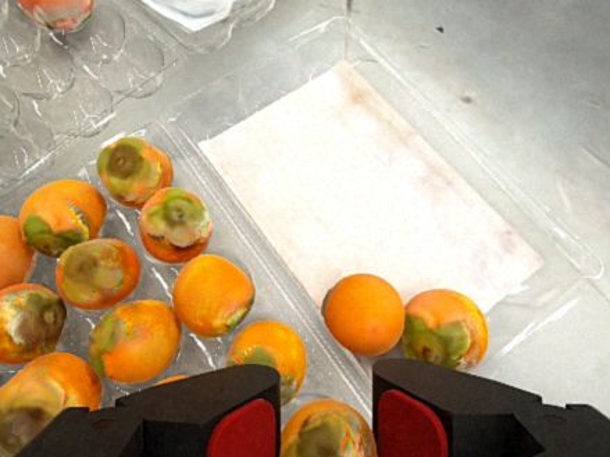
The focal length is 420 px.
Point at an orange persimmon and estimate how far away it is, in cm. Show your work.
Location: (131, 334)
Edges: (88, 341), (180, 341)
Apparent size = 180 - 88 = 92 px
Actual size ≈ 4.4 cm
Depth = focal length * actual size / apparent size = 420 * 4.4 / 92 = 20.1 cm
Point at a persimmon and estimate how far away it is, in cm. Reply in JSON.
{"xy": [327, 445], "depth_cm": 14.7}
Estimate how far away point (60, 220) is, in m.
0.225
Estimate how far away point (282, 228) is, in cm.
26.7
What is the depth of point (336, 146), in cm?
29.0
